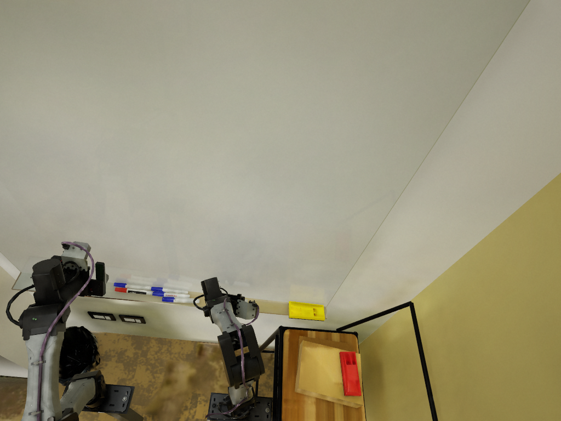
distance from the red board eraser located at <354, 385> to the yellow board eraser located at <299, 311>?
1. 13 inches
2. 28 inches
1.
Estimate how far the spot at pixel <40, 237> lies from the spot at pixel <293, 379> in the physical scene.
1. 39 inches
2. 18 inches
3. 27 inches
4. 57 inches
1.
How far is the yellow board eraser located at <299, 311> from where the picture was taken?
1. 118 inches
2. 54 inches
2.
